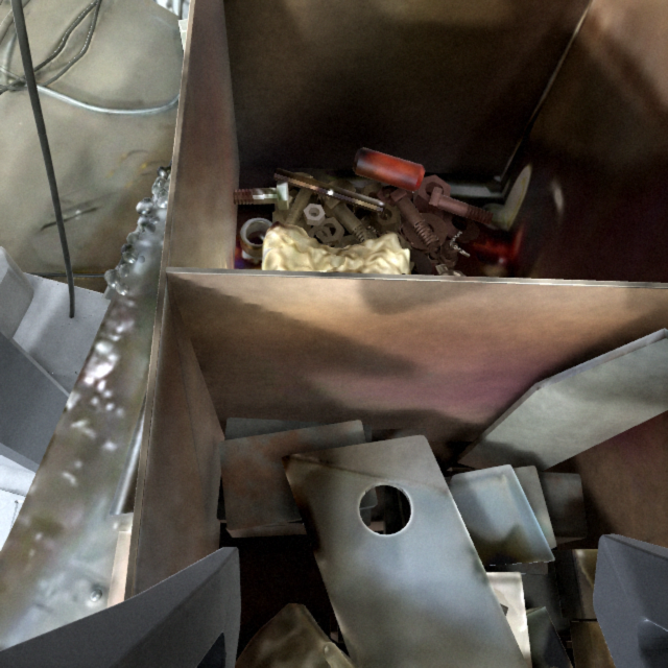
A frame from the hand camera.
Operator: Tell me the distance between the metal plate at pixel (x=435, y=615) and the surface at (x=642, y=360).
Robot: 10.0 cm
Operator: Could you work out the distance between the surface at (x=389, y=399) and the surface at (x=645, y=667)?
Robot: 14.4 cm
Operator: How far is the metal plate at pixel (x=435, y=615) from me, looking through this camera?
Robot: 19.1 cm
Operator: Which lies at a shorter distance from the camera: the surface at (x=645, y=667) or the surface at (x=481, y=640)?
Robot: the surface at (x=645, y=667)
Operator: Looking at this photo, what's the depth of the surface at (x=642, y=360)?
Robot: 15.9 cm
